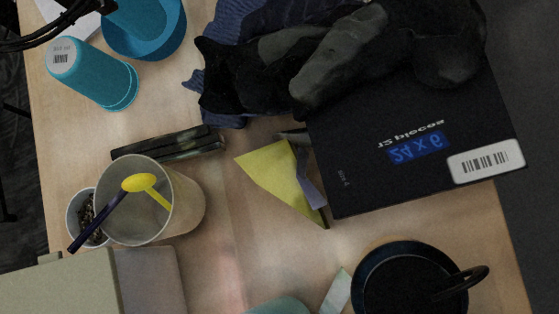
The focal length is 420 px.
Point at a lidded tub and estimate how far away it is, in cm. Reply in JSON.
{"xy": [96, 305], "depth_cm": 41.2}
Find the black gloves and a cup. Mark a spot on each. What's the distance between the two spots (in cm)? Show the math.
Black gloves: pixel (378, 41), depth ≈ 41.0 cm
Cup: pixel (126, 205), depth ≈ 51.9 cm
Gap in the image plane ≈ 32.0 cm
Depth gap = 51.9 - 41.0 = 10.9 cm
Distance = √(gap in the image plane² + depth gap²) = √(32.0² + 10.9²) = 33.8 cm
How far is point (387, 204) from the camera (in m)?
0.434
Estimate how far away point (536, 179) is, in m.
1.320
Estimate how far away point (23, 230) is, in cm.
192.0
